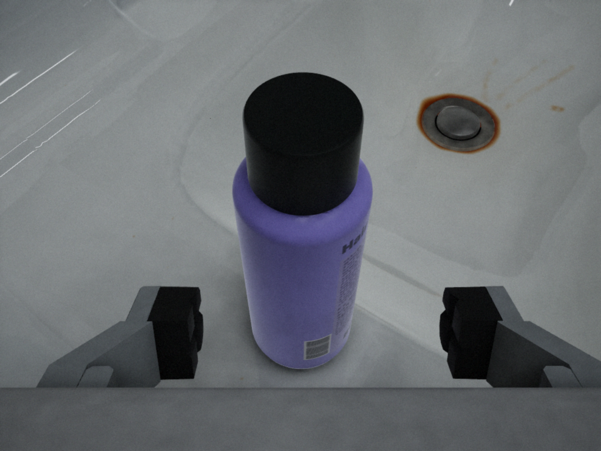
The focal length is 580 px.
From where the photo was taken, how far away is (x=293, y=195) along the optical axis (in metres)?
0.146

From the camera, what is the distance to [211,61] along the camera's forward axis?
13.46 inches

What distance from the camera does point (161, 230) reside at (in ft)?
0.881

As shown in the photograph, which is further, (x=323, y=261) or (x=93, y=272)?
(x=93, y=272)

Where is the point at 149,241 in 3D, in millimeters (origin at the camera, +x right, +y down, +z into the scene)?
(-69, 7, 265)

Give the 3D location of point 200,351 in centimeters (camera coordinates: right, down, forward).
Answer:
(-4.1, 5.1, 23.4)

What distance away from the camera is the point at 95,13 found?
337 millimetres

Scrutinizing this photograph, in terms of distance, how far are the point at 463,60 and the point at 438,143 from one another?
0.337 ft

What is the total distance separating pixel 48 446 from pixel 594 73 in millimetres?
544

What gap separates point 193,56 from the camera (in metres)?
0.345

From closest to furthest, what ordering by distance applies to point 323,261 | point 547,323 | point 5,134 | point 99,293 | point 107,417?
point 107,417
point 323,261
point 99,293
point 5,134
point 547,323

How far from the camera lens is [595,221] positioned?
389 millimetres

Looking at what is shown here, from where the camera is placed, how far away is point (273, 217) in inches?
6.07

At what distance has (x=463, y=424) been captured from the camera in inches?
3.69

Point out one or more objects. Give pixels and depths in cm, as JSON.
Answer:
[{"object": "purple shampoo bottle", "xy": [281, 272], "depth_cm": 16.8}]

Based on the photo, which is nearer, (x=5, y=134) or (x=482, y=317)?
(x=482, y=317)

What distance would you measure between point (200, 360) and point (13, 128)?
0.541ft

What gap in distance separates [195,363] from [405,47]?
1.326 feet
